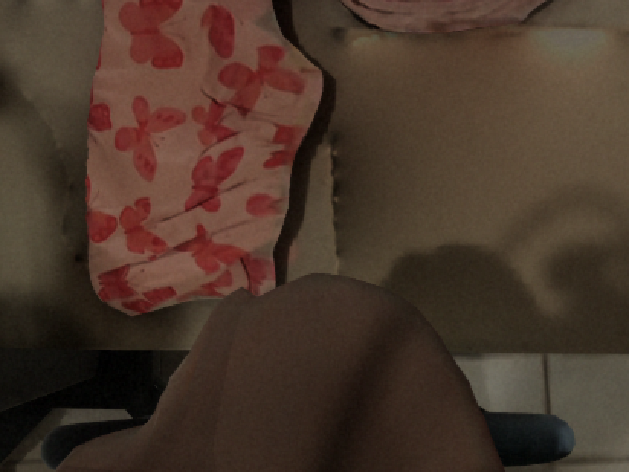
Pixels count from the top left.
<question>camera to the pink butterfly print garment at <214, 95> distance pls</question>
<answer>~0.399 m</answer>
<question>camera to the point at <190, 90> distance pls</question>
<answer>~0.400 m</answer>
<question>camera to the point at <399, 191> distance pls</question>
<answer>~0.425 m</answer>
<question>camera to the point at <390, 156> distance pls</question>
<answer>~0.429 m</answer>
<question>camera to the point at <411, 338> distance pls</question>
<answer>~0.145 m</answer>
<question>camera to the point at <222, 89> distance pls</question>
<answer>~0.398 m</answer>
